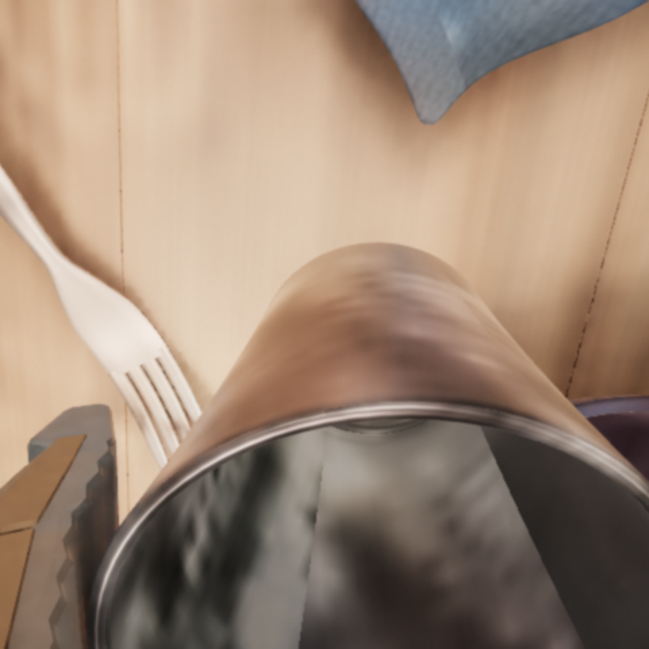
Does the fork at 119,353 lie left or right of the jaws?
It's left for the fork at 119,353.
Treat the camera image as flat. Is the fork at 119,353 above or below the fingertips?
In the camera image, the fork at 119,353 is above the fingertips.
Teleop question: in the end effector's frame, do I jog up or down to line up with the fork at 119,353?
Move down.
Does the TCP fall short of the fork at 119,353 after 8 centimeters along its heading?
yes
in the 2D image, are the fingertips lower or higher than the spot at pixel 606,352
In the 2D image, the fingertips appear lower than the spot at pixel 606,352.
